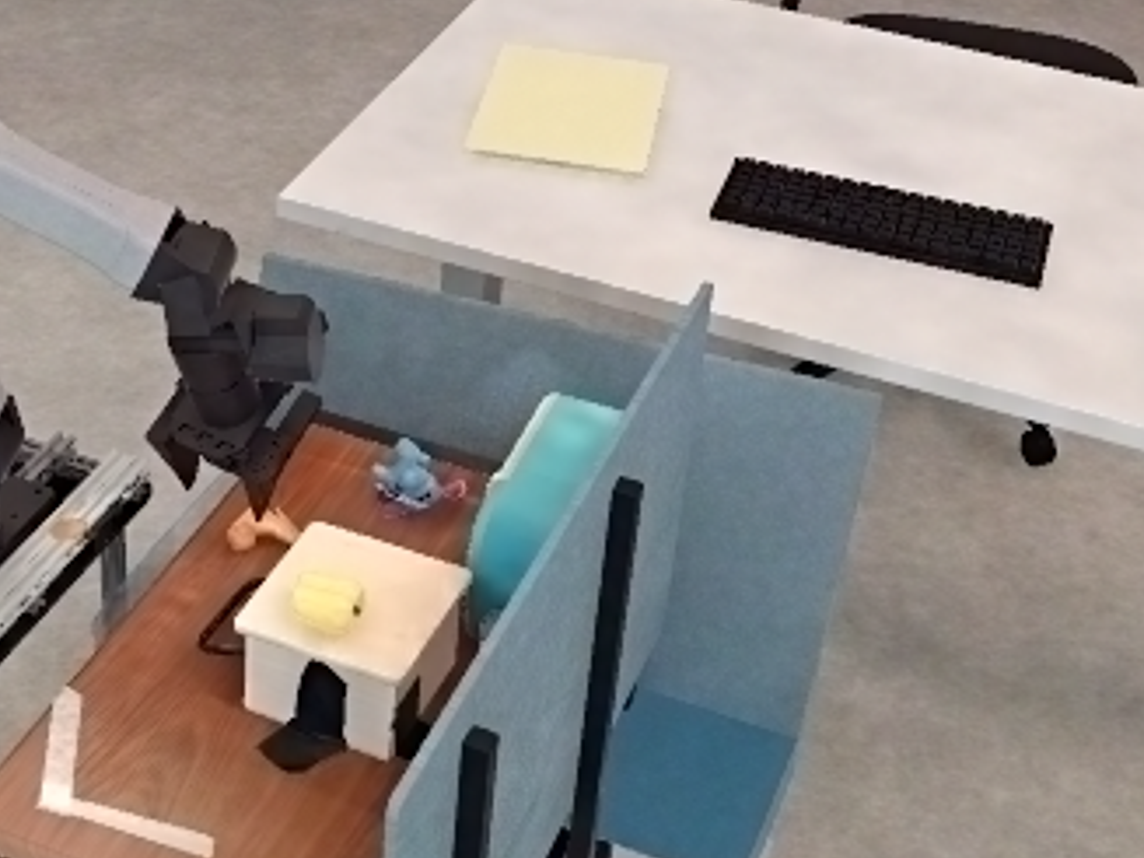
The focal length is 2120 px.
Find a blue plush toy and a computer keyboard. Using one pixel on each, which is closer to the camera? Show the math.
Blue plush toy: at (411, 478), depth: about 196.6 cm
Computer keyboard: at (914, 225), depth: about 232.9 cm
Depths: 196.6 < 232.9
Closer: blue plush toy
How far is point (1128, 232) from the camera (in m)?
2.365
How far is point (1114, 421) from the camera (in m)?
2.068
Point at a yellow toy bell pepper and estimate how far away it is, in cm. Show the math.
Pixel: (341, 618)
Opposite edges: (294, 597), (363, 610)
Apparent size = sqrt((363 - 294)^2 + (610 - 597)^2) = 70 px
Real size: about 5.6 cm
Depth = focal length * real size / apparent size = 2120 * 5.6 / 70 = 169.6 cm
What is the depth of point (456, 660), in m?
1.831
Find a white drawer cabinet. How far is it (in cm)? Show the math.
Pixel: (320, 719)
Opposite edges: (302, 773), (377, 539)
Apparent size = sqrt((377 - 302)^2 + (773 - 539)^2) = 246 px
Real size: about 20.5 cm
Depth = focal length * real size / apparent size = 2120 * 20.5 / 246 = 176.7 cm
